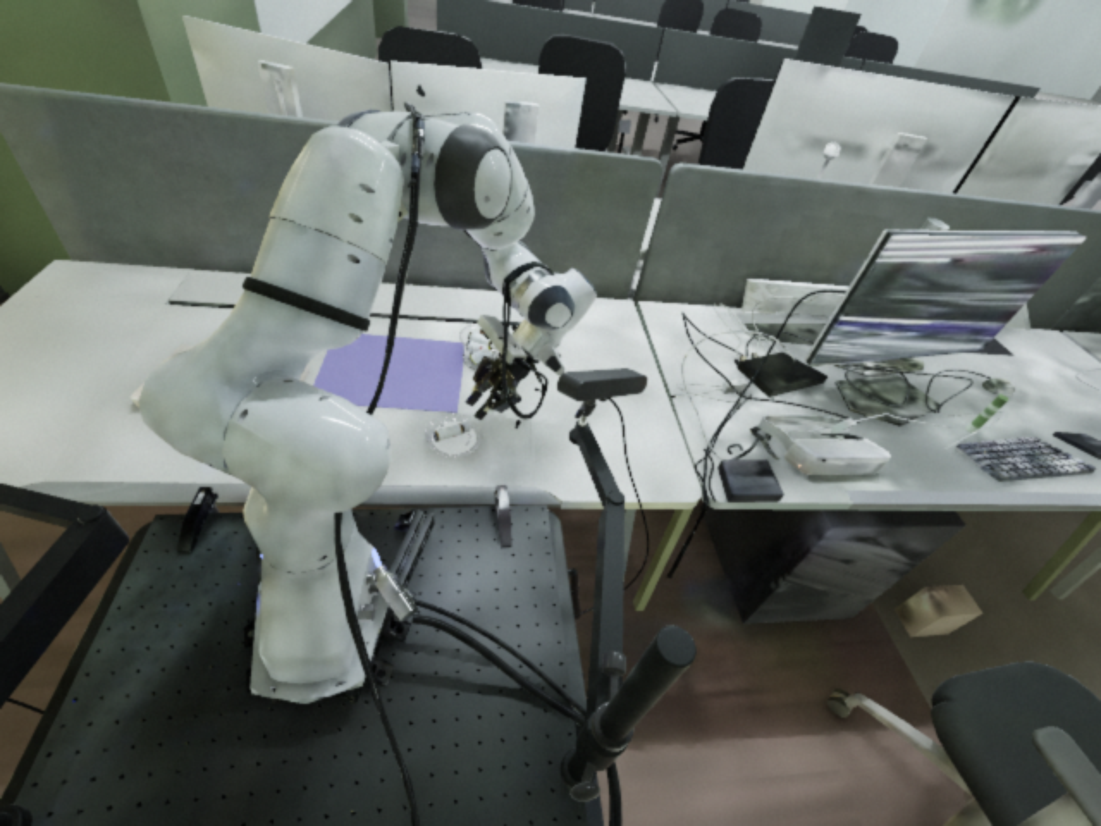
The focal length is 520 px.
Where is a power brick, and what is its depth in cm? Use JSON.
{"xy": [749, 487], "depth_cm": 109.7}
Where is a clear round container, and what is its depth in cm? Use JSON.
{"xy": [453, 444], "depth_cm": 110.4}
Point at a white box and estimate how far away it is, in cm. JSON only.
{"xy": [814, 451], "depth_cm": 115.4}
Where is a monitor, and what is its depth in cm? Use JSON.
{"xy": [910, 308], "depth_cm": 126.7}
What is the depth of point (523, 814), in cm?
63.3
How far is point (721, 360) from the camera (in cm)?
146.2
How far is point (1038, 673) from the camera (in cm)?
124.4
